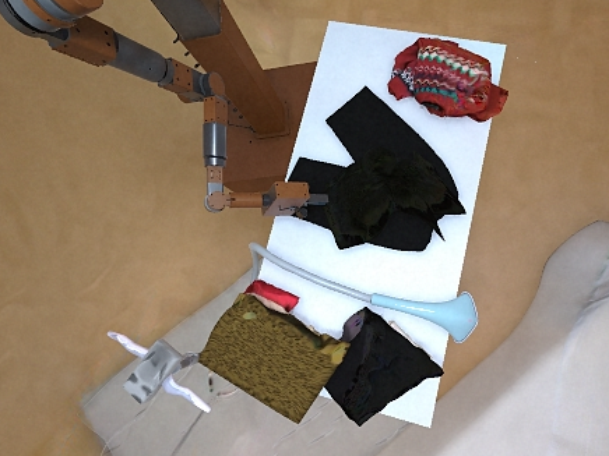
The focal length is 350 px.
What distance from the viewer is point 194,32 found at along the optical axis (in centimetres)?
108.7

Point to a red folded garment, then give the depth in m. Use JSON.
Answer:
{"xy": [266, 289], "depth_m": 1.066}

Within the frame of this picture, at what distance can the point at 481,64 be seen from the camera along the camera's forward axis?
3.218 feet

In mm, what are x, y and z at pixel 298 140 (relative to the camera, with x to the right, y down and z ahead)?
(-15, -290, 1166)

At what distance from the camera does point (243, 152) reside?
1729 mm

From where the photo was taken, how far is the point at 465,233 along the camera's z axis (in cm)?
98.1

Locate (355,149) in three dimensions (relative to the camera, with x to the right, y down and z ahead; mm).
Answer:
(167, -249, 1101)

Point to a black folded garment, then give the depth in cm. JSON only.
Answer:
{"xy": [362, 370], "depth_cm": 88.6}

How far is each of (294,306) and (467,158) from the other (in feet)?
2.29

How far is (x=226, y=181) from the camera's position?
1722 mm

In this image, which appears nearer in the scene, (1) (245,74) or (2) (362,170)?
(2) (362,170)

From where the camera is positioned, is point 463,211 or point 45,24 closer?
point 45,24

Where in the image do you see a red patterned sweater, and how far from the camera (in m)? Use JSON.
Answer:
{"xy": [426, 62], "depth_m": 1.028}

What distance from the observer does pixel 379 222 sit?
0.99m

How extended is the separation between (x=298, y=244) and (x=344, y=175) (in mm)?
262

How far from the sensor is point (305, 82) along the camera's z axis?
5.642 ft

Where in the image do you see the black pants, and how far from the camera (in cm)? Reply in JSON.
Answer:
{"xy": [354, 120], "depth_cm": 112.1}

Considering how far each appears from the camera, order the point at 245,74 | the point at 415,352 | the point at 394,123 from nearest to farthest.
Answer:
the point at 415,352 → the point at 394,123 → the point at 245,74

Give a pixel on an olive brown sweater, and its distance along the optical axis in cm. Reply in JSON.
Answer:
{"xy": [291, 364], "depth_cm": 89.7}

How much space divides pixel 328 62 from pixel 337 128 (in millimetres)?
252

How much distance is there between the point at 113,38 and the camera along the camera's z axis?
741 millimetres

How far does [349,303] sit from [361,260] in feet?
0.44
